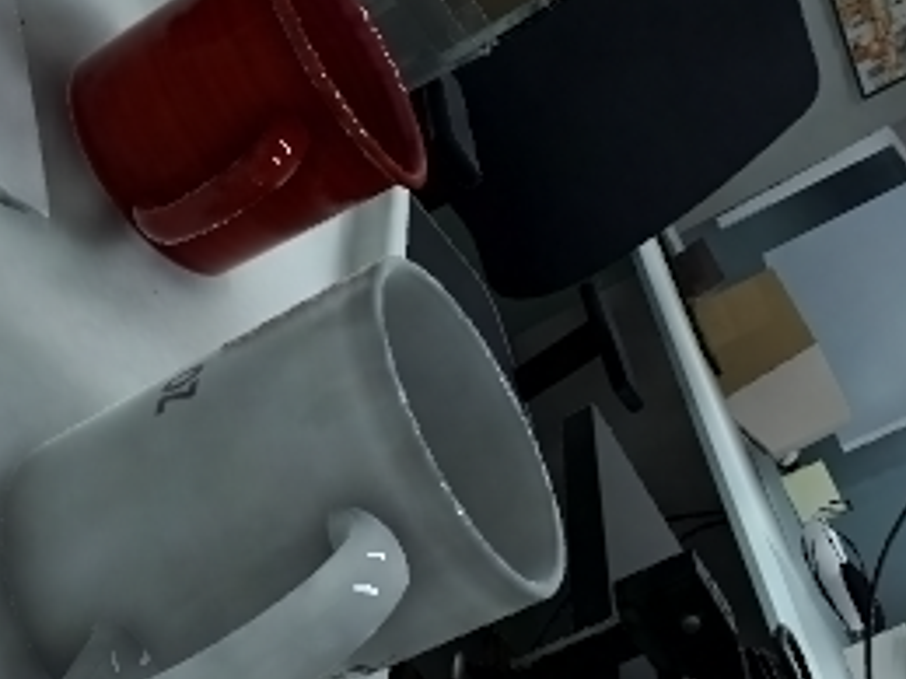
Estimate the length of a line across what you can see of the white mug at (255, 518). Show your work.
Physical size: about 12.3 cm
Opposite edges: (21, 620), (517, 405)
Size in pixels = sqrt((517 - 21)^2 + (620 - 405)^2) = 541 px
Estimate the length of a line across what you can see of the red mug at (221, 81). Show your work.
Physical size: about 7.9 cm
Opposite edges: (167, 0), (318, 226)
Size in pixels = sqrt((318 - 167)^2 + (226 - 0)^2) = 272 px
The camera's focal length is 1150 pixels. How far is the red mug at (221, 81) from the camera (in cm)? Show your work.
Depth = focal length * physical size / size in pixels = 1150 * 7.9 / 272 = 33.4 cm
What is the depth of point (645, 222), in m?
1.82
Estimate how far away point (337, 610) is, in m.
0.19
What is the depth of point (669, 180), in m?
1.79
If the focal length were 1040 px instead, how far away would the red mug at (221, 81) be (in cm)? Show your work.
Depth = focal length * physical size / size in pixels = 1040 * 7.9 / 272 = 30.2 cm
